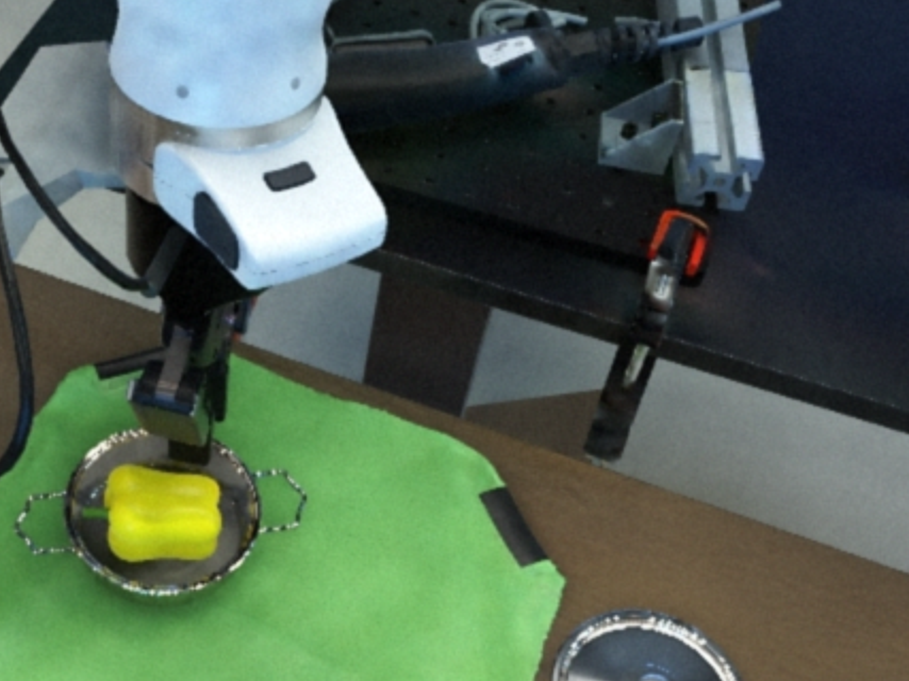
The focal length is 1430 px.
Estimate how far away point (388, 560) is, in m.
0.737
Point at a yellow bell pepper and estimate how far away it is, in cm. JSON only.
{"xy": [169, 528], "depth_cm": 69.6}
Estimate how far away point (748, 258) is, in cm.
83.3
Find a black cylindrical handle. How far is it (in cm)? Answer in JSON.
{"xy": [367, 77], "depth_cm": 81.6}
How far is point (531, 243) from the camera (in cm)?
82.9
